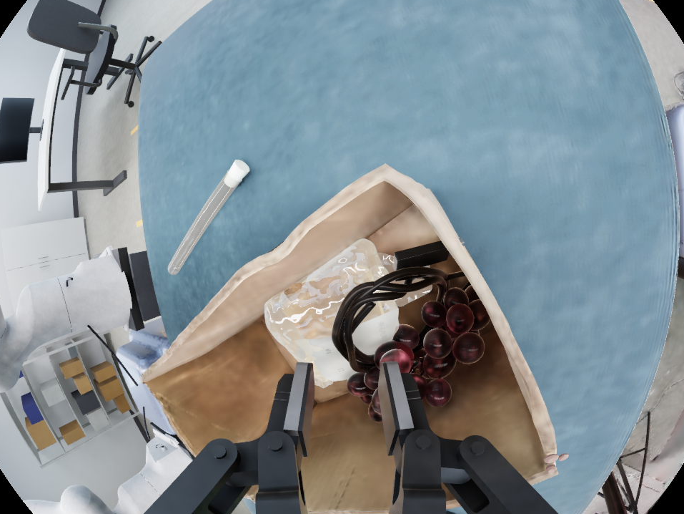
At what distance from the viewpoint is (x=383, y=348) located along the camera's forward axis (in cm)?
17.9

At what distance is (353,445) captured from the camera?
17.0 centimetres

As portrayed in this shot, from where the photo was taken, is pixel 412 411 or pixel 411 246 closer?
pixel 412 411

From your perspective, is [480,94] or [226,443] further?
[480,94]

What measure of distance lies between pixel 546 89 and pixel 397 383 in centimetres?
24.2

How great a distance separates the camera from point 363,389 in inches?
7.30

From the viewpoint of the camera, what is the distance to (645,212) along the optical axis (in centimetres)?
13.3

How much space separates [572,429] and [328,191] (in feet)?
1.190

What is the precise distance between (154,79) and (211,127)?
225 mm

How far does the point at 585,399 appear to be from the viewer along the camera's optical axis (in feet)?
0.577

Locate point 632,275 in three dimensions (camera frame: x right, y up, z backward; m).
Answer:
(0.255, -0.018, -0.146)

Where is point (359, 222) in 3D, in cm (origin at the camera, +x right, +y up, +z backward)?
(0.7, 1.4, -11.2)

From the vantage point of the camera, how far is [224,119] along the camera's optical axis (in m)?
0.282

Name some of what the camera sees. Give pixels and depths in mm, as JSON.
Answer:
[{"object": "clear tube", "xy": [189, 241], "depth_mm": 313}]

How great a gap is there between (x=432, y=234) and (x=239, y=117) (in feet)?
0.792

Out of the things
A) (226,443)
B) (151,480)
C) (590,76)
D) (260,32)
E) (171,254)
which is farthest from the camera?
(151,480)

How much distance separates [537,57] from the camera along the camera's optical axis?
14.9 centimetres

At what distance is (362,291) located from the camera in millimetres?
142
